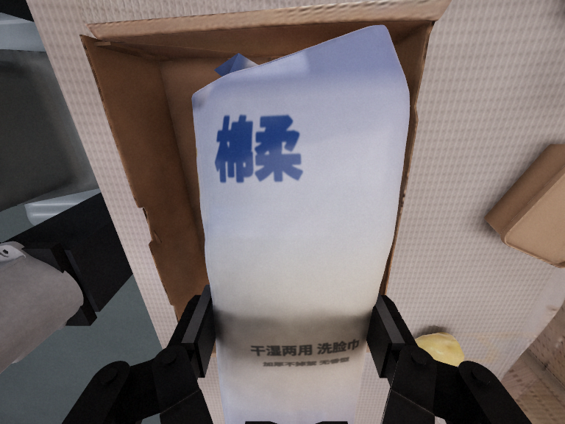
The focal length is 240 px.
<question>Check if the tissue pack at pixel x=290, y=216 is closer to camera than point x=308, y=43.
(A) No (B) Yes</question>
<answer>(B) Yes</answer>
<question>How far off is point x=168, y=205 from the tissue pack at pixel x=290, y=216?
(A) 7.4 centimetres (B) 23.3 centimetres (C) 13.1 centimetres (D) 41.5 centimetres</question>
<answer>(B) 23.3 centimetres</answer>
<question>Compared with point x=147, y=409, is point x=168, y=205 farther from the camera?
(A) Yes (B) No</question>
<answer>(A) Yes</answer>
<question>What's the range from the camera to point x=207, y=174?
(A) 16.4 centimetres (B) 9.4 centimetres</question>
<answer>(B) 9.4 centimetres</answer>
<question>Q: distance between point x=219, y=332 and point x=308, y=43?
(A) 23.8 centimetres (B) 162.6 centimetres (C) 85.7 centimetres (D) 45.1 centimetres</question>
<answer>(A) 23.8 centimetres</answer>
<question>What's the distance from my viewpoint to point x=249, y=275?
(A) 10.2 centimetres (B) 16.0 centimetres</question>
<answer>(A) 10.2 centimetres</answer>
